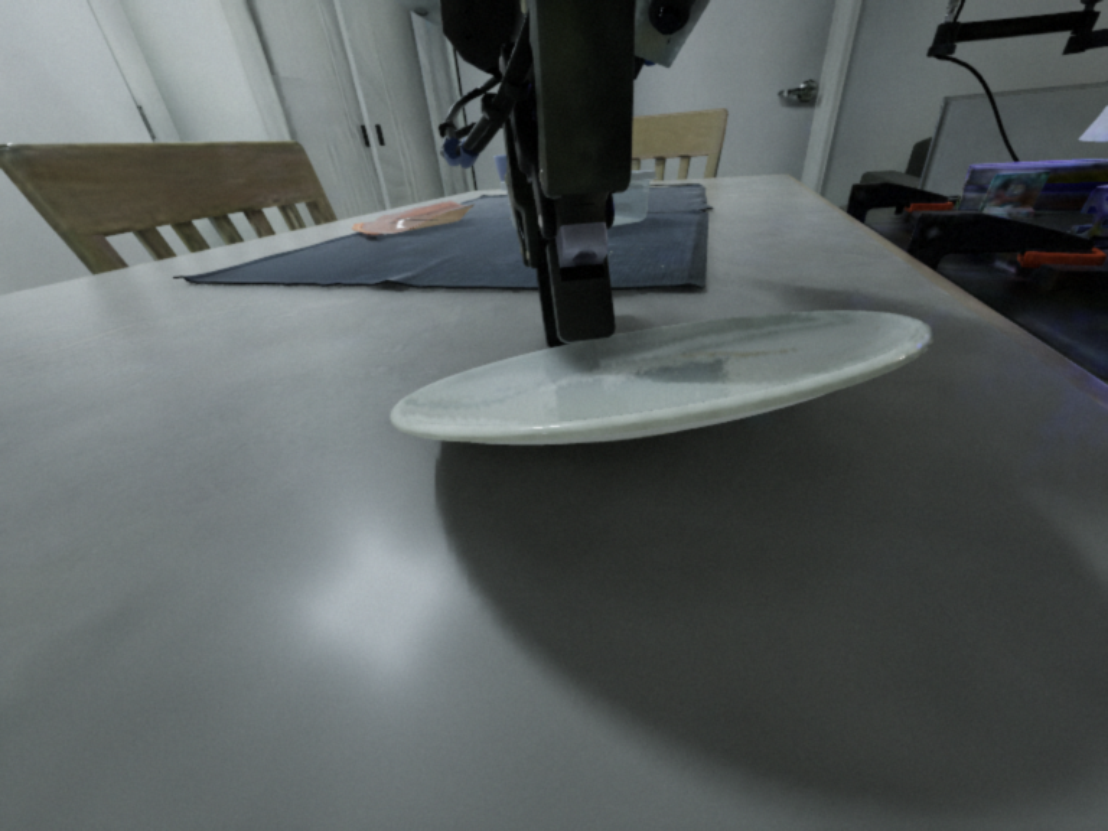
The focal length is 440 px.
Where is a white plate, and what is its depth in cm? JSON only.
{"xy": [657, 359], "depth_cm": 16.5}
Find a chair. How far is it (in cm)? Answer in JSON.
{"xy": [140, 189], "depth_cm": 55.5}
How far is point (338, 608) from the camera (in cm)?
9.3
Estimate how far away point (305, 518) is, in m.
0.118
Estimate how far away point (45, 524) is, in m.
0.123
